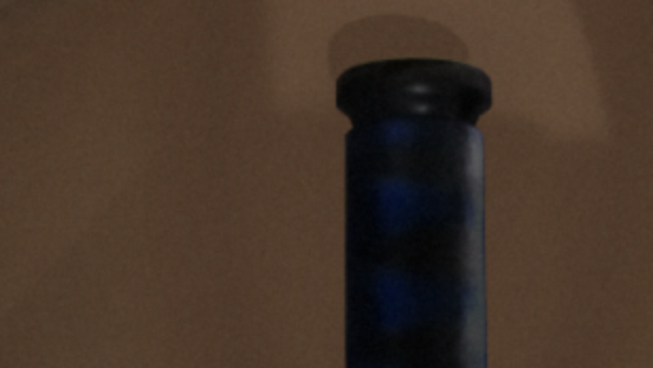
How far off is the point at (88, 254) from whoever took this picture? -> approximately 102 millimeters
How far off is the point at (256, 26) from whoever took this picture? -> approximately 132 millimeters
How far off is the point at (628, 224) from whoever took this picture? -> approximately 134 millimeters
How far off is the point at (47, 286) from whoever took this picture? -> approximately 93 millimeters
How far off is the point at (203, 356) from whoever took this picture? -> approximately 145 millimeters
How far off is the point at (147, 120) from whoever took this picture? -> approximately 114 millimeters
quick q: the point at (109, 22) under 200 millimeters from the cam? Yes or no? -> yes
